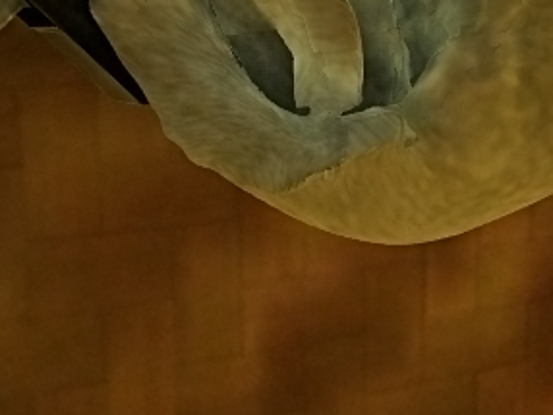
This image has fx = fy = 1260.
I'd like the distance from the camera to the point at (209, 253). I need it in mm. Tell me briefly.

About 285 millimetres.

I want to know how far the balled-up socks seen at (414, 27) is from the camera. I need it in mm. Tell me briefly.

That's 193 millimetres.

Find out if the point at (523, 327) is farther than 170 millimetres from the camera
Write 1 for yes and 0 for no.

1

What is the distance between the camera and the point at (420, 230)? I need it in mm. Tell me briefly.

The point at (420, 230) sits about 194 millimetres away.

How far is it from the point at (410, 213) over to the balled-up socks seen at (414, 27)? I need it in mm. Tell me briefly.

That's roughly 29 millimetres.

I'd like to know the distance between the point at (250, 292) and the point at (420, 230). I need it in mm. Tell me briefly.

It comes to 103 millimetres.

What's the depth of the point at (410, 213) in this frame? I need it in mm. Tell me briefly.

The point at (410, 213) sits about 189 millimetres away.

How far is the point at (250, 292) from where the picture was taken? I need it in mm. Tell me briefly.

Roughly 293 millimetres from the viewpoint.

